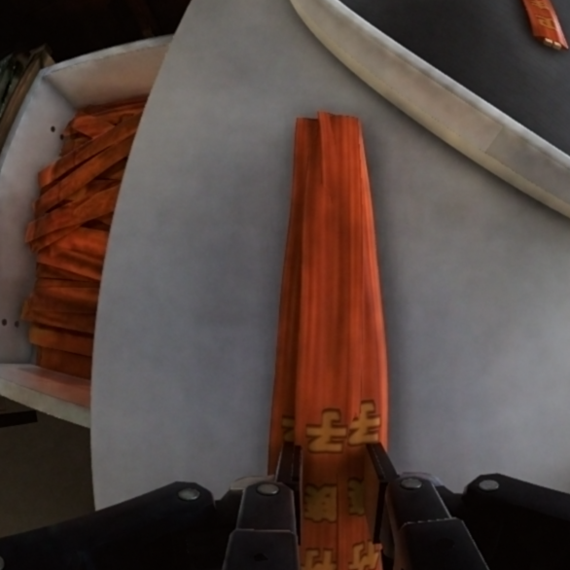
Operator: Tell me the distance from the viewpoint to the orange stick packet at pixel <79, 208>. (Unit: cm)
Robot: 30.3 cm.
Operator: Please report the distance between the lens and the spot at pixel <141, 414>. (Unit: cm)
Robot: 13.9 cm.
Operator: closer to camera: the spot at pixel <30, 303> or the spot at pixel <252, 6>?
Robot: The spot at pixel <252, 6>.
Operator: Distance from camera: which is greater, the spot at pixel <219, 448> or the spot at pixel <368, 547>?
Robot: The spot at pixel <219, 448>.
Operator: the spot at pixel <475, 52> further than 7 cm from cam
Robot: Yes.
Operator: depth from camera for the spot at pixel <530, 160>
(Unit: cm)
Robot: 11.3 cm.
